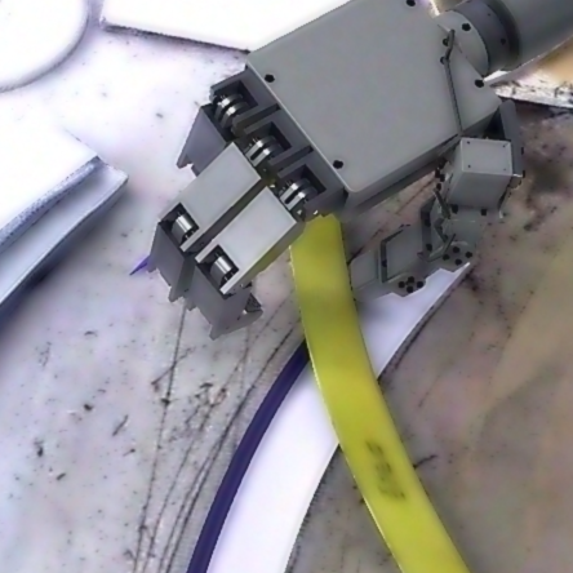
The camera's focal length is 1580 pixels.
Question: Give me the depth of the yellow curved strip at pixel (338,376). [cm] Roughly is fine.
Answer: 87

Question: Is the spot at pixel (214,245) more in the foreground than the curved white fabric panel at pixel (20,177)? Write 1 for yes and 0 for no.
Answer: 1

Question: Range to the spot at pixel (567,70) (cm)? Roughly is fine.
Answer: 104

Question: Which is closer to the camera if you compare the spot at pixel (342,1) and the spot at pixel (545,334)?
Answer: spot at pixel (545,334)

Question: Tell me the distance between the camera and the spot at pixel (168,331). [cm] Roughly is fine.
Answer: 93

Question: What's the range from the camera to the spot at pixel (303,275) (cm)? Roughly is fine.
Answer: 92

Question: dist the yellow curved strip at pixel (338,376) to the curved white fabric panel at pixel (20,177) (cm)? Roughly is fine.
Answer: 23

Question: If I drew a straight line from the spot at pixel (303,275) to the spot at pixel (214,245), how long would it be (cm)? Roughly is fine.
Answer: 13

